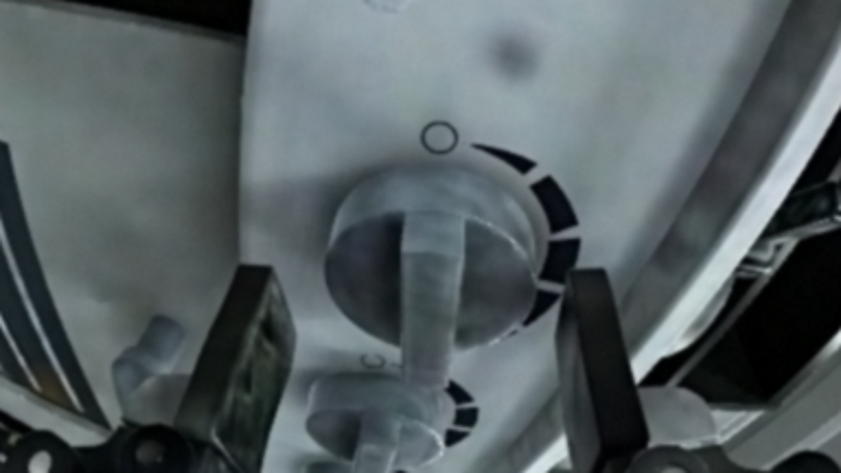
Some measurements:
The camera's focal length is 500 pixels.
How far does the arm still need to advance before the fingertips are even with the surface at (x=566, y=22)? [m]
0.010 m in the pointing direction.
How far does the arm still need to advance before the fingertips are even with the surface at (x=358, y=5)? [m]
0.010 m in the pointing direction.
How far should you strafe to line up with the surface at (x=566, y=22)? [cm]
2.5 cm right, approximately.
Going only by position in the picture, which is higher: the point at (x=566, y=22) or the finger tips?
In the picture, the point at (x=566, y=22) appears higher than the finger tips.
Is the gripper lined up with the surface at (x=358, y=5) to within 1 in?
No.
